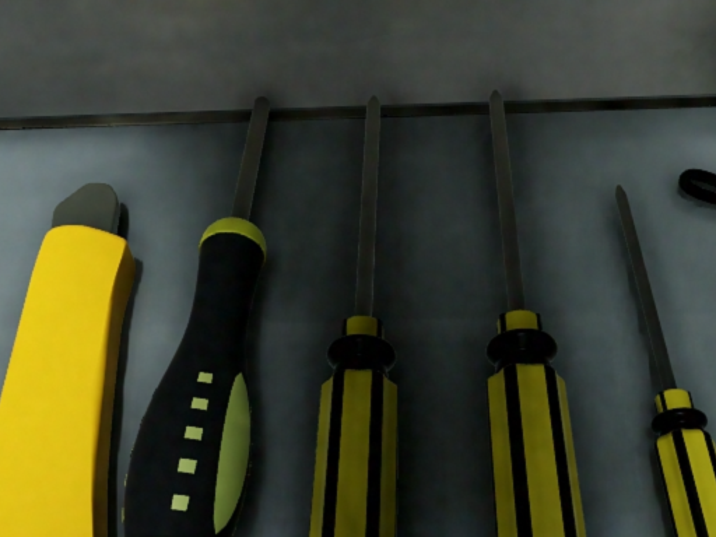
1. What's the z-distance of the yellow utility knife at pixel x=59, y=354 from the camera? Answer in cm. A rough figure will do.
20 cm
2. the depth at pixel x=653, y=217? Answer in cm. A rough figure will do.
24 cm
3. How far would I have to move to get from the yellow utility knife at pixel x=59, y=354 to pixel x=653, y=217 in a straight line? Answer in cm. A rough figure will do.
18 cm
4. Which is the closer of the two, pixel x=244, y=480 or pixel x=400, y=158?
pixel x=244, y=480
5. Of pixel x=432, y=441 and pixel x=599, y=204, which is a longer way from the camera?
pixel x=599, y=204
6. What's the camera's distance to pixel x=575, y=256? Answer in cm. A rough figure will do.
23 cm
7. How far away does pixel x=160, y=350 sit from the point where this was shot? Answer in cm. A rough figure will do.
22 cm
